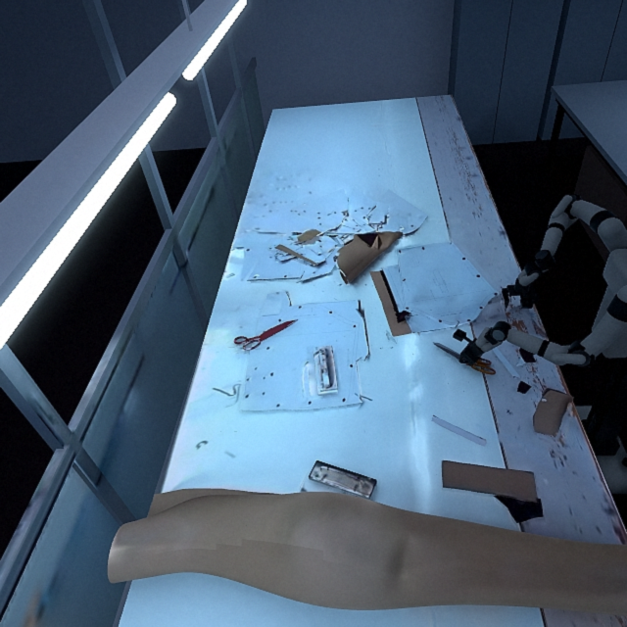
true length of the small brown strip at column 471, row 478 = 0.31 m
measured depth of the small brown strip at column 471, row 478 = 1.73 m
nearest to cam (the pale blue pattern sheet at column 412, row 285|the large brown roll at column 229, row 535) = the large brown roll
